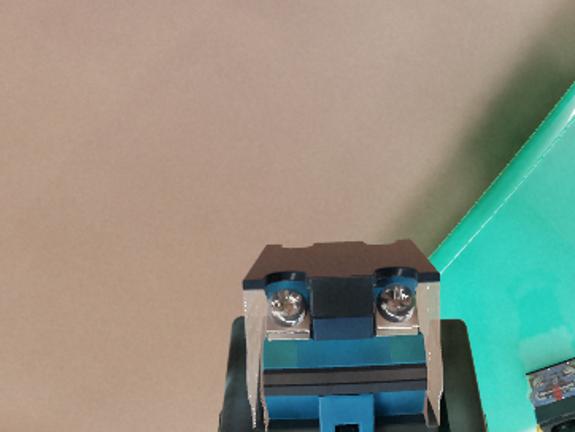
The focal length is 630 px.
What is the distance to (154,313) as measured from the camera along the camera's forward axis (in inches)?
13.16

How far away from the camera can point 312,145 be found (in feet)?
0.808

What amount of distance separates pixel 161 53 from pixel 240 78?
3.0 centimetres

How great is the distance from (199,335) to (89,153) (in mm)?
138

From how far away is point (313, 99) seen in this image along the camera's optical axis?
23.0cm

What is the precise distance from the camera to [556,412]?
342 mm

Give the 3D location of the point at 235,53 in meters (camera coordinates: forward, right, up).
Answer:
(0.216, -0.019, 0.057)

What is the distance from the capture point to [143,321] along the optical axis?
0.341 meters

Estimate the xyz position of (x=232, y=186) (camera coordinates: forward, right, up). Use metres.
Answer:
(0.264, -0.023, 0.012)

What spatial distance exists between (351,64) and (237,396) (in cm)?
14.8

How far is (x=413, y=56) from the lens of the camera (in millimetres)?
214

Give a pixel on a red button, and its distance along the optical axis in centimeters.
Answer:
[550,386], 35.4 centimeters

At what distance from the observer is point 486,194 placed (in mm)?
225

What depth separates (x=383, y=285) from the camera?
0.098 metres

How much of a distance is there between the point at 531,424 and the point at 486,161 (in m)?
0.272
